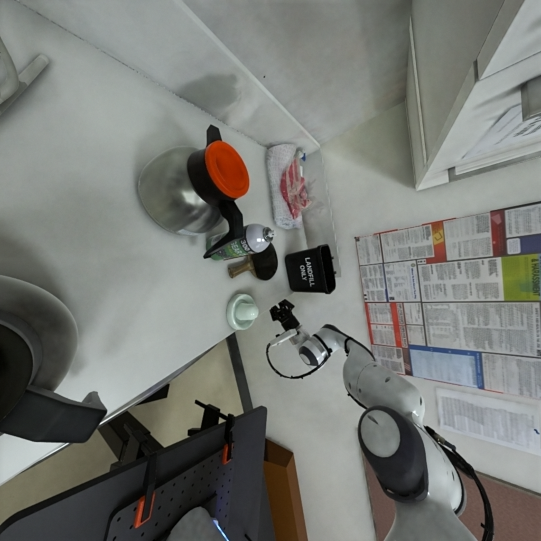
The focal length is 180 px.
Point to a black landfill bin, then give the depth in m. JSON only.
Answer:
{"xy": [307, 278], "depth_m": 0.724}

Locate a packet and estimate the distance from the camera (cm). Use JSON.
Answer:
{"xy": [277, 160], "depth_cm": 74.2}

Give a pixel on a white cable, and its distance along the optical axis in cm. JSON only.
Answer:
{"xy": [12, 87], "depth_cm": 22.0}

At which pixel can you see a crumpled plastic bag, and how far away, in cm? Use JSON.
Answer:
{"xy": [289, 189], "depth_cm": 74.7}

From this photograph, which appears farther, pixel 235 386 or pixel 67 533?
pixel 235 386

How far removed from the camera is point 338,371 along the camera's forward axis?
3.422ft

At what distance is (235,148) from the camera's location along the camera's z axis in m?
0.605

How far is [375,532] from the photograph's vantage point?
3.623 ft

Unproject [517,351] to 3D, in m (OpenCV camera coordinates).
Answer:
(0.859, 0.282, 0.643)

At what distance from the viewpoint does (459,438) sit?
79.0cm

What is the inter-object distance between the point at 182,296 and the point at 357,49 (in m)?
0.725

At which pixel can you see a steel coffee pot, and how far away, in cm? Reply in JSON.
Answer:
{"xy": [164, 179], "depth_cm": 30.5}

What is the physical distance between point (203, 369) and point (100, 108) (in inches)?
57.74

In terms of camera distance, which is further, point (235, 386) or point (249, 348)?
point (235, 386)

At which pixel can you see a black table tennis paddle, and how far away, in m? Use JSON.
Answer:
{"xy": [260, 266], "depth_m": 0.625}

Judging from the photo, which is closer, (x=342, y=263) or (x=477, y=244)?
(x=477, y=244)

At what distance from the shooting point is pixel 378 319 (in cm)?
86.6

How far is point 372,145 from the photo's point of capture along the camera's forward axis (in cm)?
75.5

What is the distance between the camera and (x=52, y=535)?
282mm

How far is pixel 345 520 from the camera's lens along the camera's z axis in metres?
1.234

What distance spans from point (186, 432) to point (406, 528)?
1.398 metres

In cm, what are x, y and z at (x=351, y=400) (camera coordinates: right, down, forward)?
(45.4, 72.7, 103.5)

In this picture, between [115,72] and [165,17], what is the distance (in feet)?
0.439
